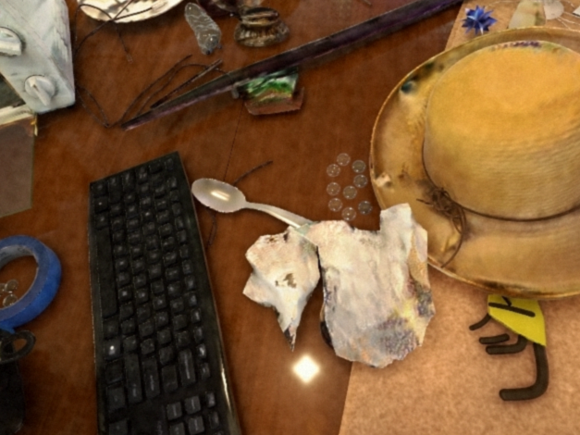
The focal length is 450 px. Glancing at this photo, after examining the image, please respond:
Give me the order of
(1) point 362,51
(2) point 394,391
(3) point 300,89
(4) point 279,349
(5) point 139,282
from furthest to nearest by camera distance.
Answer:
(1) point 362,51, (3) point 300,89, (5) point 139,282, (4) point 279,349, (2) point 394,391

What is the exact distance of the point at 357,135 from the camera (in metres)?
0.58

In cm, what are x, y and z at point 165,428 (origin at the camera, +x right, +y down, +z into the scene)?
(-11.9, 20.0, 42.3)

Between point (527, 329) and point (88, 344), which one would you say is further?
point (88, 344)

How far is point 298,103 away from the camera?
24.02 inches

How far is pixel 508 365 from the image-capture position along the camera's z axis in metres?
0.43

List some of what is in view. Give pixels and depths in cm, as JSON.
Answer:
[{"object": "green brown packet", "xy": [264, 102], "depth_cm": 60.7}, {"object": "black keyboard", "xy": [141, 225], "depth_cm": 53.5}, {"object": "blue tape roll", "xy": [14, 308], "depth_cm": 49.1}, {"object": "crumpled whitish sheet", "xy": [358, 288], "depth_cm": 44.5}, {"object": "long dark strip", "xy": [401, 16], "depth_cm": 64.2}]

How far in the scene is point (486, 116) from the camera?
1.359 feet

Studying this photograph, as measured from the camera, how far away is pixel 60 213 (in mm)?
578

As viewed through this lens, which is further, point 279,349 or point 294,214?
point 294,214

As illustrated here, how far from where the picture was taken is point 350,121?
0.59 metres

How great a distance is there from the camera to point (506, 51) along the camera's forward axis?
1.495 ft

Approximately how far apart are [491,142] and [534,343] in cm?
19.6

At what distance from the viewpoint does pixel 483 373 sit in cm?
42.9

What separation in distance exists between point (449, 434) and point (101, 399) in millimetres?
337

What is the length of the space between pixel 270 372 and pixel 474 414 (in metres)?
0.19

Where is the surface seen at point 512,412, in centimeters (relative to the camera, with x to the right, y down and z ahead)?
(20.2, 17.7, 41.1)

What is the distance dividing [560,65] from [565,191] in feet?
0.39
